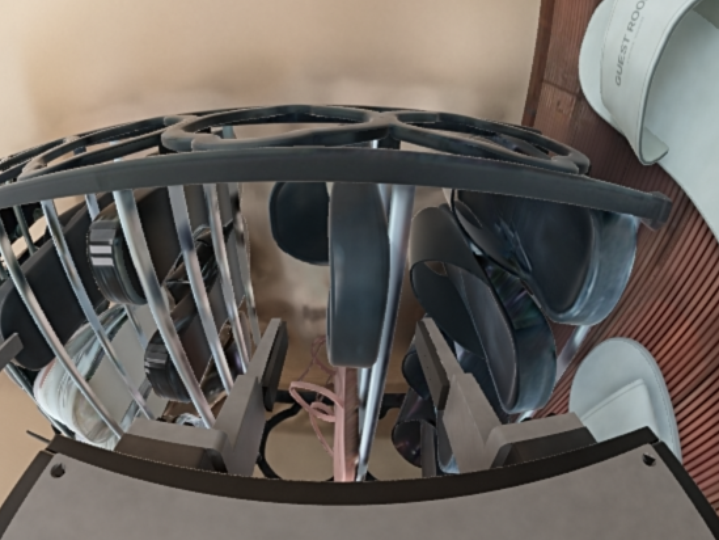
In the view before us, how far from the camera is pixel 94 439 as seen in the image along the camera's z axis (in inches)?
9.79

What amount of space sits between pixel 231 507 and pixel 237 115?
0.269 metres

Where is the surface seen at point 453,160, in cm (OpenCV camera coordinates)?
(3.9, -4.5, 12.9)

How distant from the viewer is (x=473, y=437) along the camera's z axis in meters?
0.081

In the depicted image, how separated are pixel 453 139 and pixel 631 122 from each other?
0.115m

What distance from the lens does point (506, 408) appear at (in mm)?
226

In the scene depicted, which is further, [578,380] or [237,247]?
[237,247]

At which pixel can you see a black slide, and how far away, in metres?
[305,216], 0.314 metres

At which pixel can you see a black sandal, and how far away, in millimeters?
(106, 230), 144 millimeters

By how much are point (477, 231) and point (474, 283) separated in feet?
0.171

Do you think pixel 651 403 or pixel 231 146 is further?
pixel 651 403

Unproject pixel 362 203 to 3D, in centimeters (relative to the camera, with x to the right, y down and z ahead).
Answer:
(0.2, -3.5, 17.5)

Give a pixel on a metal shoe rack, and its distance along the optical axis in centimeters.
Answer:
(204, 163), 12.6 centimeters

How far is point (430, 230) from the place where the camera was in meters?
0.354

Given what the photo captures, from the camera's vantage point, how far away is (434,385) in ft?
0.372

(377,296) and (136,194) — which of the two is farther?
(136,194)

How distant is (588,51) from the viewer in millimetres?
189

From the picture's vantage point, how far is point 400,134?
175mm

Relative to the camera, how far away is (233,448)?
0.071 metres

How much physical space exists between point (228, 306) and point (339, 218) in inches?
8.52

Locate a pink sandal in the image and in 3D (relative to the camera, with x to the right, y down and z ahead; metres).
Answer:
(343,406), at (-0.015, 0.136, 0.313)
